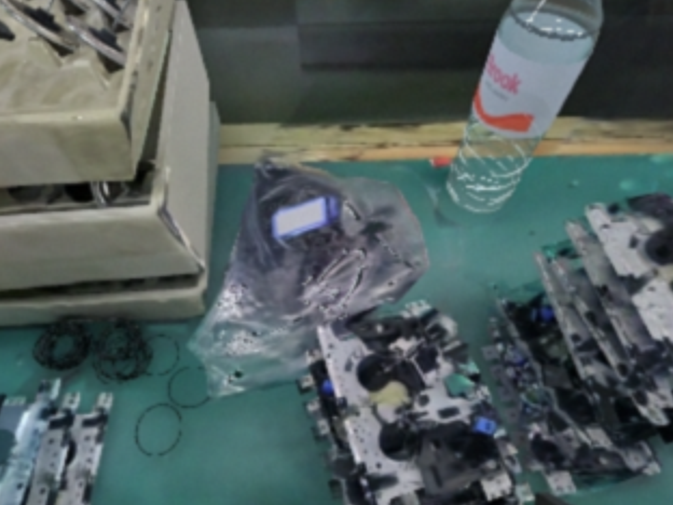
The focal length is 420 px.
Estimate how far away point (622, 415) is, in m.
0.260
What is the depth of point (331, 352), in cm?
26.4
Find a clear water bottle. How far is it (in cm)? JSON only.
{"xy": [551, 48], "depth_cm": 25.7}
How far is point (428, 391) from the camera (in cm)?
25.0
